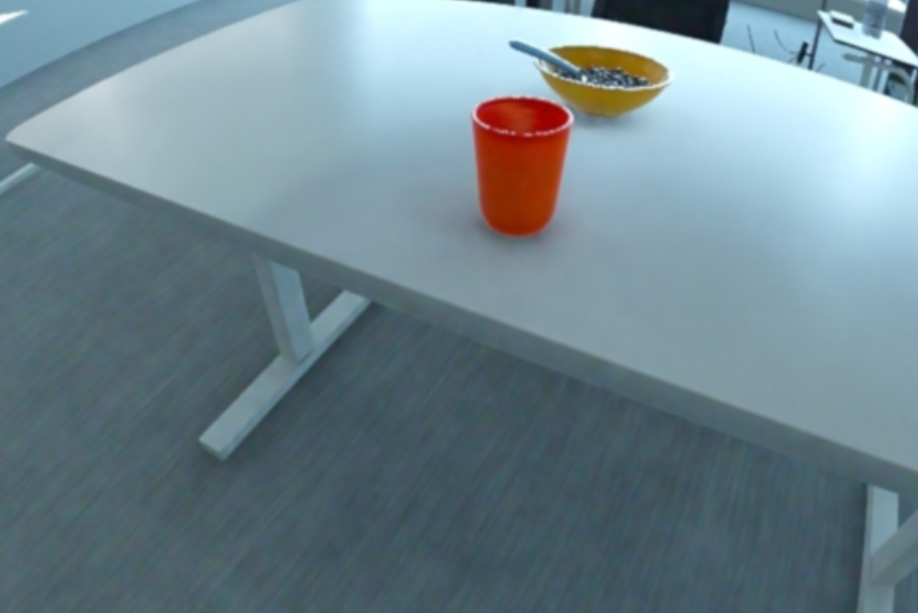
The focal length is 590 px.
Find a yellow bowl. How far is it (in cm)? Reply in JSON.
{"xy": [578, 98], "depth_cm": 56.1}
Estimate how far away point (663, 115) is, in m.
0.61
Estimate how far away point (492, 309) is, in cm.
36.7
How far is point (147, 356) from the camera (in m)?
1.32
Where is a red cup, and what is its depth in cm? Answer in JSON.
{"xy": [512, 164], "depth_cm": 37.9}
